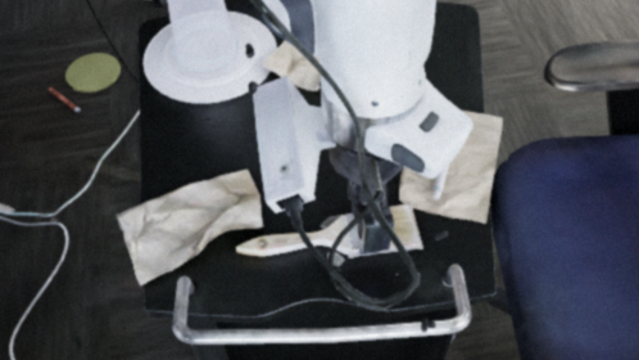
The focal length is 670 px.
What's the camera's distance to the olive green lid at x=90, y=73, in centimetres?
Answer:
195.8 centimetres
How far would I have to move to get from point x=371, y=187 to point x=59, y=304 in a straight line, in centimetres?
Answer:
113.7 centimetres
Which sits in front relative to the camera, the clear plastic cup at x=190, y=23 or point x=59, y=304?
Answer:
the clear plastic cup at x=190, y=23
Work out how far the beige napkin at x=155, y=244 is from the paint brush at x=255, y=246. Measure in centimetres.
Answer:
11.6 centimetres
